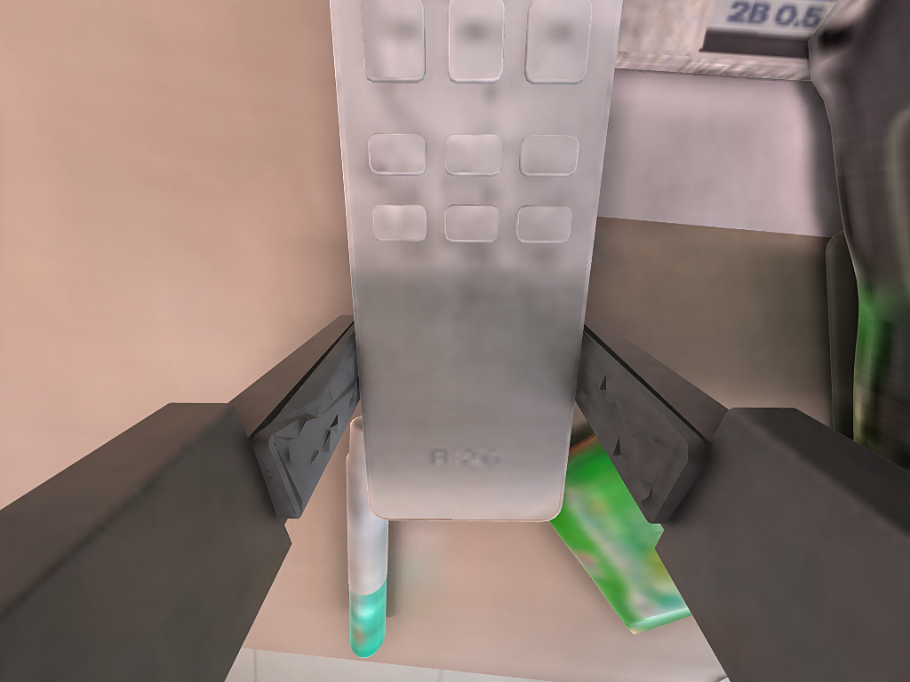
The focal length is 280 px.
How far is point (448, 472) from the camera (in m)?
0.064
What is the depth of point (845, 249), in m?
0.082
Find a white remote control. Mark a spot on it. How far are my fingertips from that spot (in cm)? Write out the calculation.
Where the fingertips would meet: pixel (466, 347), depth: about 7.0 cm
White remote control: pixel (452, 416), depth: about 6.1 cm
Forward = object depth - fingertip depth = 6.1 - 7.0 = -0.9 cm
Right of the fingertips: about -0.3 cm
Down from the fingertips: about 1.5 cm
Straight-line distance = sqrt(forward^2 + right^2 + down^2) = sqrt((-0.9)^2 + (-0.3)^2 + 1.5^2) = 1.8 cm
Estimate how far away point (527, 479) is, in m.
0.065
